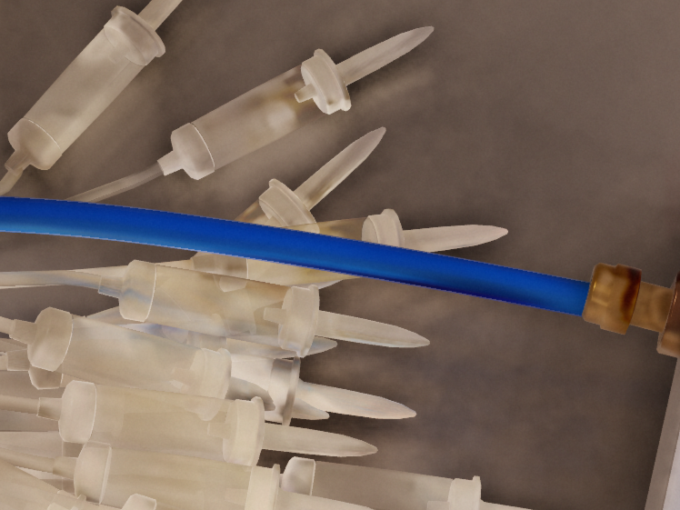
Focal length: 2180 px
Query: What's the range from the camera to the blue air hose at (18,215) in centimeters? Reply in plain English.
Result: The blue air hose at (18,215) sits about 50.3 cm away.
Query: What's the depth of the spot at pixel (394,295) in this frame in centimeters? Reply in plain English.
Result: Maybe 55.6 cm.
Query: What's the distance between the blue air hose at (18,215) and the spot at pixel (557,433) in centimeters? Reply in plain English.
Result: Around 14.5 cm.
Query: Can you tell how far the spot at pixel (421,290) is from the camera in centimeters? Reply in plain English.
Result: Around 55.6 cm.
